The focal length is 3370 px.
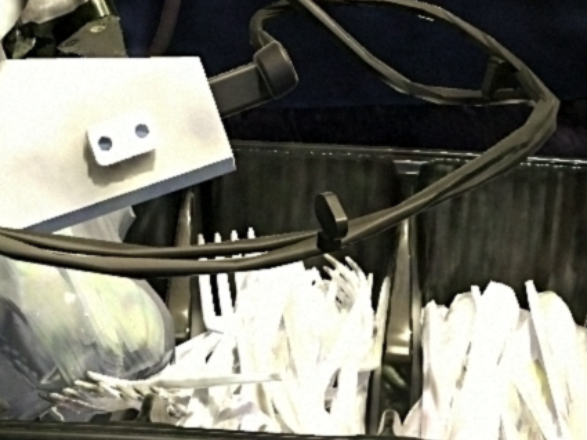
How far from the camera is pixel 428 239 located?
135.5 cm

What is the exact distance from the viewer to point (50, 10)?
3.683ft

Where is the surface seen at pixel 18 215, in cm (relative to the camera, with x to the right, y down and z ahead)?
(-8.3, -0.1, 102.3)

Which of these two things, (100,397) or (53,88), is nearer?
(53,88)

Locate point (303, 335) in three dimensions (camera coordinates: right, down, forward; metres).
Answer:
(0.004, 0.044, 1.280)

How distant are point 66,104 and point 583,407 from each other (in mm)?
313

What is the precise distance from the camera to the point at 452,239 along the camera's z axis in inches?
53.48

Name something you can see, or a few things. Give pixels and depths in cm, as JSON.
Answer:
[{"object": "plastic fork", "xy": [227, 381], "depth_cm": 121.1}, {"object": "plastic utensil", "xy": [463, 323], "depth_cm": 133.5}, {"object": "knives", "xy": [551, 324], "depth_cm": 133.5}]

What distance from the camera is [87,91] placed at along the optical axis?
1030 mm

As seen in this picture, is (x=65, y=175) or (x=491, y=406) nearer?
(x=65, y=175)

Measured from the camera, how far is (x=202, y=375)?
4.061 feet

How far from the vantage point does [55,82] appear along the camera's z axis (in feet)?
3.387

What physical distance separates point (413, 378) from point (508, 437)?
2.90 inches

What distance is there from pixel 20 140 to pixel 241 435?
180 millimetres

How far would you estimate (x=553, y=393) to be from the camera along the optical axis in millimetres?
1262

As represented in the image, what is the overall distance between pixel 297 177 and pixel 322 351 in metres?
0.087

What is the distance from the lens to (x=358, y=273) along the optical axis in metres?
1.315

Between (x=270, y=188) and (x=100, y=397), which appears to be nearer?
(x=100, y=397)
